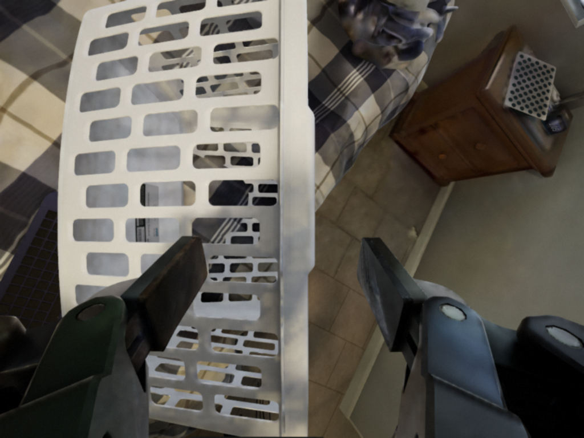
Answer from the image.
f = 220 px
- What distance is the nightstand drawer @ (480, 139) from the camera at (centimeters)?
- 122.5 cm
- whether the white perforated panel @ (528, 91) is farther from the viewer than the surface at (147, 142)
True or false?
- True
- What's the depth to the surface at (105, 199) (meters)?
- 0.278 m
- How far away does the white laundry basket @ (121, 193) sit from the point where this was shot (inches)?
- 12.2 in
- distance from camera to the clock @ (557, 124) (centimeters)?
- 108.7 cm
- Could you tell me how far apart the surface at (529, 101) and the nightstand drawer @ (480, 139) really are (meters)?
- 0.235 m
